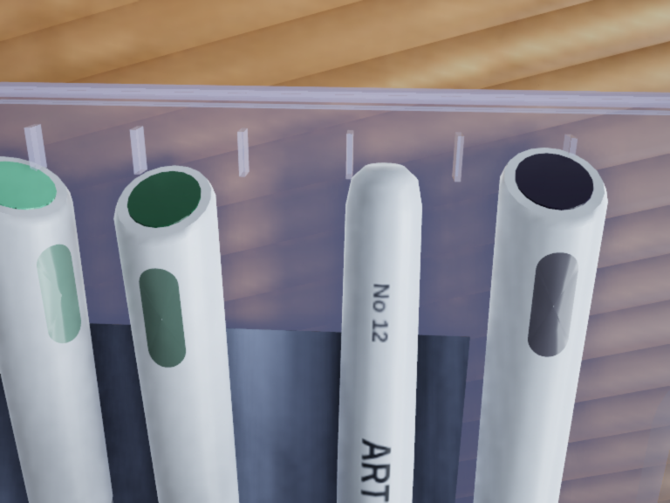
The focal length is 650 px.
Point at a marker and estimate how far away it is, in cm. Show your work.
Location: (390, 419)
Opposite edges: (342, 332), (417, 334)
Apparent size = sqrt((417 - 342)^2 + (334 - 332)^2) = 75 px
True size ≈ 1.0 cm
Distance from the camera = focal length * true size / apparent size = 650 * 1.0 / 75 = 8.7 cm
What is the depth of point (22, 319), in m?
0.085
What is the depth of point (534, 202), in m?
0.078
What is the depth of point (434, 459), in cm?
10.4
